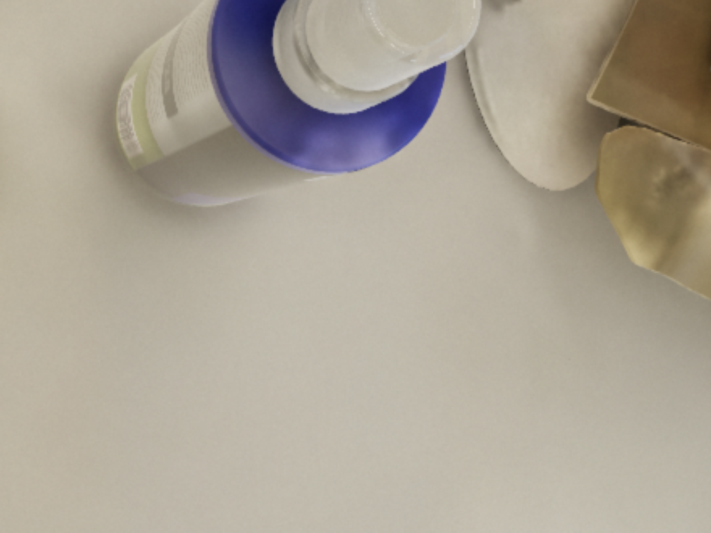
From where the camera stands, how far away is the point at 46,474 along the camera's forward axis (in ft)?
1.35

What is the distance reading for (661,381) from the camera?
0.47m

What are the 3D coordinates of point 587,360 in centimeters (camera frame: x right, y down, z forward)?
(7.3, 3.0, 46.6)

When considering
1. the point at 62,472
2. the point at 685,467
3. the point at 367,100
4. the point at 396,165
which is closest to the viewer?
the point at 367,100

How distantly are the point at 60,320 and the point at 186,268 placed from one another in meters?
0.04

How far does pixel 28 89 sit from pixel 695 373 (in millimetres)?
230

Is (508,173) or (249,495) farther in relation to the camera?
(508,173)

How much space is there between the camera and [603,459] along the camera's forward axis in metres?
0.47

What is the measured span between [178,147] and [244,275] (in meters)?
0.09

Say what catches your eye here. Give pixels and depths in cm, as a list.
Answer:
- spray bottle [202,110]: 31.1 cm

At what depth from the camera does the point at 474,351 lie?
0.46 metres

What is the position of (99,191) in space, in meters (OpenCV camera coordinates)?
(-0.074, -0.022, 0.419)

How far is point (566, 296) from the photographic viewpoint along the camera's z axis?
0.47 metres

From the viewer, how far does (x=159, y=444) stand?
1.388 ft

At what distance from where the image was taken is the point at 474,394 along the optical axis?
45.4 centimetres

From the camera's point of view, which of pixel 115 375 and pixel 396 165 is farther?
pixel 396 165

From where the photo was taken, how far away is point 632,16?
43.3cm

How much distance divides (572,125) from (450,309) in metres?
0.07
